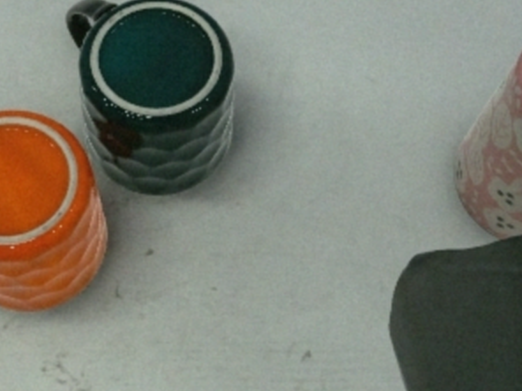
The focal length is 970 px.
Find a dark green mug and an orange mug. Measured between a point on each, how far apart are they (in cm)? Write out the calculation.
Dark green mug: pixel (168, 73), depth: about 51.1 cm
Orange mug: pixel (14, 173), depth: about 48.9 cm
Gap across the image: about 9.4 cm
Depth gap = 51.1 - 48.9 = 2.2 cm
Distance = sqrt(gap across the image^2 + depth gap^2) = sqrt(9.4^2 + 2.2^2) = 9.7 cm
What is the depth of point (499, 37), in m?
0.618
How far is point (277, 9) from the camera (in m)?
0.625
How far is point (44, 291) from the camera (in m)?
0.521
